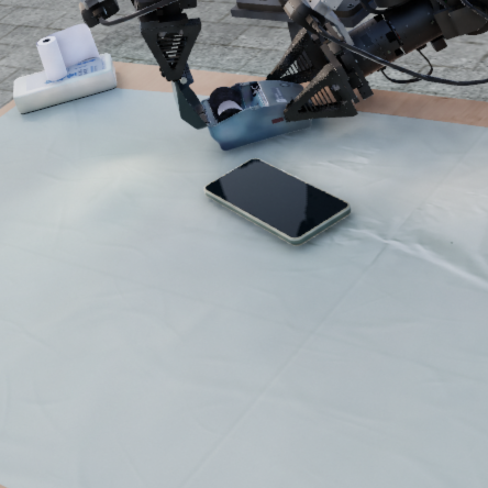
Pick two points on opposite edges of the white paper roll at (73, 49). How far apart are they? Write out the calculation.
Physical size: about 8.3 cm
Edges: (41, 61), (94, 42)
Size in pixels = sqrt((94 - 41)^2 + (61 - 42)^2) = 56 px
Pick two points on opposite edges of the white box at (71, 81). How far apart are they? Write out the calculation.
Physical size: about 14.8 cm
Edges: (13, 98), (115, 69)
Size in pixels = sqrt((115 - 13)^2 + (98 - 69)^2) = 106 px
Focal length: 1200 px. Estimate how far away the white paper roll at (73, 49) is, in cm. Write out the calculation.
Depth = focal length * physical size / size in pixels = 1200 * 8.3 / 56 = 177.9 cm
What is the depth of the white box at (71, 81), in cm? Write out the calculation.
Depth = focal length * physical size / size in pixels = 1200 * 14.8 / 106 = 167.5 cm
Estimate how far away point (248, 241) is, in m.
1.26
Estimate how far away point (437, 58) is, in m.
2.55
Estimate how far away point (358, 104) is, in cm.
143.7
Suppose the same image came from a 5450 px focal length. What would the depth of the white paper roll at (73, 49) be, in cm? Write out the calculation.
Depth = focal length * physical size / size in pixels = 5450 * 8.3 / 56 = 807.8 cm
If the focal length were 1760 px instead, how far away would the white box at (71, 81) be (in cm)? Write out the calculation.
Depth = focal length * physical size / size in pixels = 1760 * 14.8 / 106 = 245.7 cm
